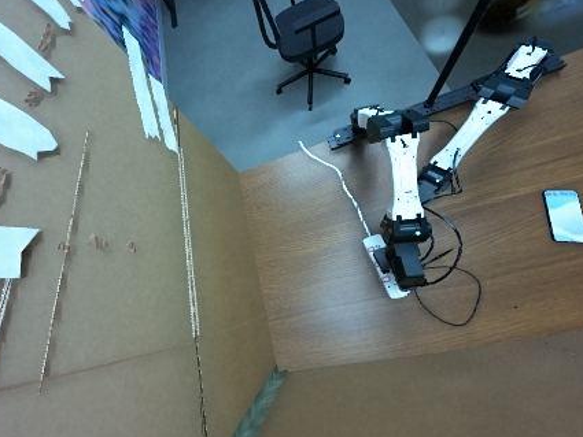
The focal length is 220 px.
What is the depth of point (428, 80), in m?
1.637
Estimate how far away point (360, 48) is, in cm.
188.5
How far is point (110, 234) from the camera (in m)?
0.313
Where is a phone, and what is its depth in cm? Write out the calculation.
Pixel: (560, 202)
Endpoints: (559, 190), (571, 242)
Span in pixels = √((571 - 559)² + (242 - 190)²) = 53 px
Physical span ≈ 15.6 cm
Depth = focal length × physical span / span in pixels = 220 × 15.6 / 53 = 64.8 cm
